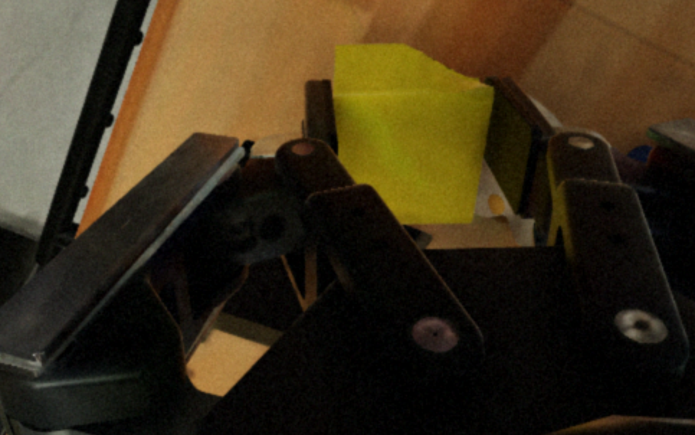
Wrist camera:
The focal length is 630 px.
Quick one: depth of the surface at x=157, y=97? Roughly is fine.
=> Approx. 22 cm.
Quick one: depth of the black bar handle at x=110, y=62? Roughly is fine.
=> Approx. 27 cm.
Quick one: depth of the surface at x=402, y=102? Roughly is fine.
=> Approx. 16 cm.
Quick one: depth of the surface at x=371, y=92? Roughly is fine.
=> Approx. 15 cm.
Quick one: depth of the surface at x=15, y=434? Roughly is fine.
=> Approx. 9 cm.
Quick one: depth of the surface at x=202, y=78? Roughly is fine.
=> Approx. 22 cm.
